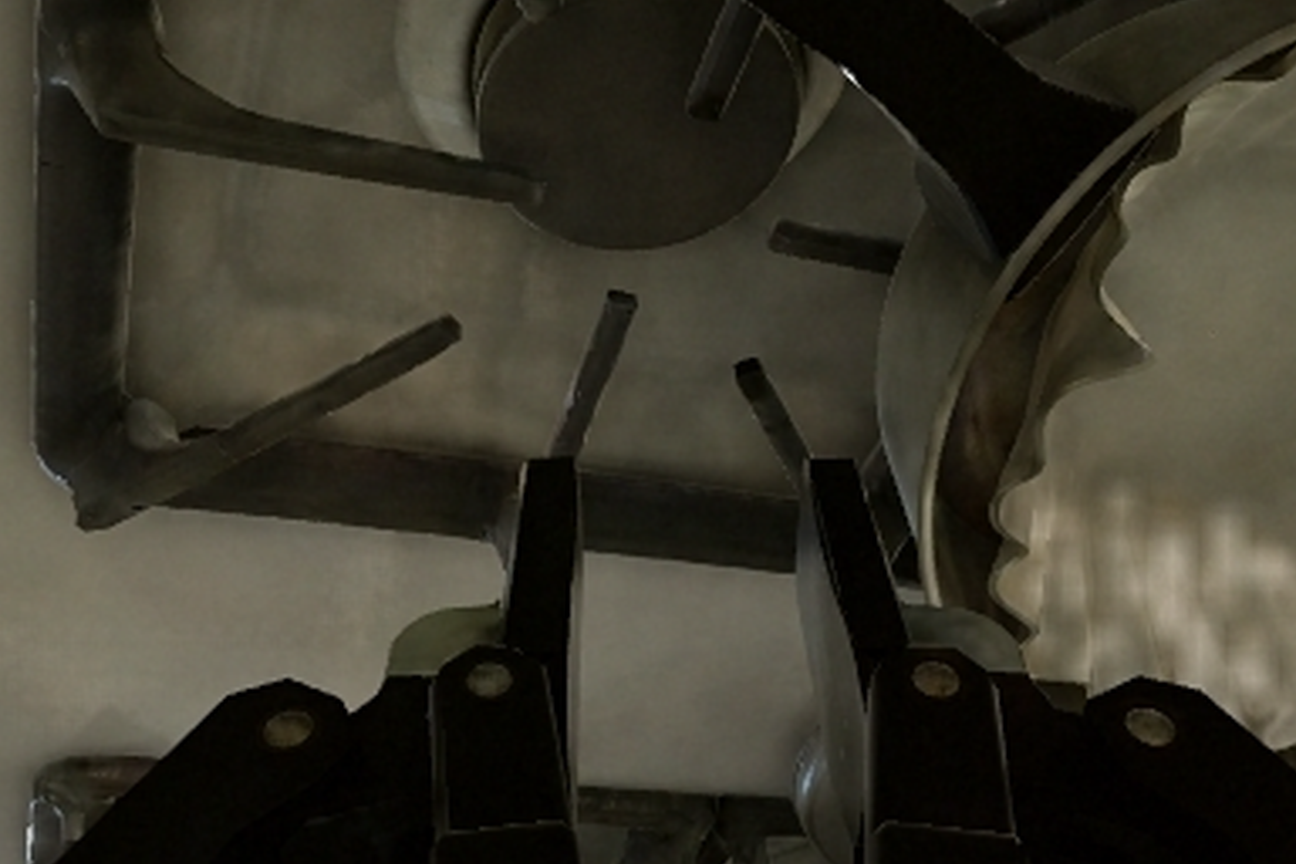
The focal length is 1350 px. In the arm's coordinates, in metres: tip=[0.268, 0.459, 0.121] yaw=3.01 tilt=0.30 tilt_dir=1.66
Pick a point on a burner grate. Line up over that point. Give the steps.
Burner grate: pixel (79, 197)
Going straight down, the gripper lands at: (626, 26)
Offset right in the image ≈ -0.109 m
Offset up in the image ≈ -0.029 m
Image right, in the arm's axes = (cos(yaw), sin(yaw)) = (cos(3.01), sin(3.01)) = (-0.991, 0.131)
Image up, in the arm's axes = (-sin(yaw), cos(yaw)) = (-0.131, -0.991)
Move = offset right · image right + offset up · image up = -0.109 · (-0.991, 0.131) + (-0.029) · (-0.131, -0.991) = (0.112, 0.014) m
New position = tip + move = (0.268, 0.459) + (0.112, 0.014) = (0.380, 0.473) m
Length of the move = √(0.112² + 0.014²) = 0.113 m
Lined up before the move (within 0.02 m)? 0.113 ≥ 0.02, so no
